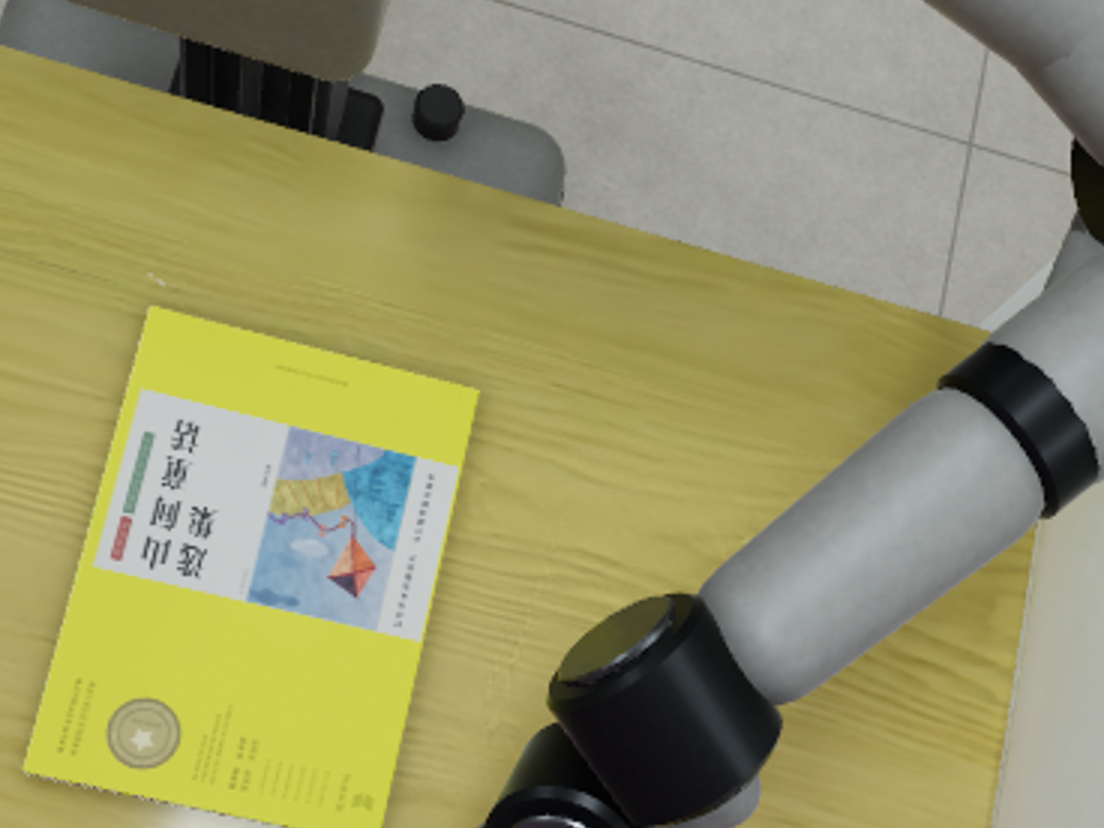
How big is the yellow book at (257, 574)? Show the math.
Actual size ~ 24.0 cm
Endpoints: (199, 809), (314, 348)
Apparent size = sqrt((314 - 199)**2 + (809 - 348)**2) = 475 px
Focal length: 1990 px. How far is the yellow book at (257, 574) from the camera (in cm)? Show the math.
Depth = focal length * actual size / apparent size = 1990 * 24.0 / 475 = 100.5 cm
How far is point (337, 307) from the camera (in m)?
1.036
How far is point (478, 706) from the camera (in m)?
1.007
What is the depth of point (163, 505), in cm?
98.1
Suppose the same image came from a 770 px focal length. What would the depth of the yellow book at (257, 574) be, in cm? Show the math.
Depth = focal length * actual size / apparent size = 770 * 24.0 / 475 = 38.9 cm
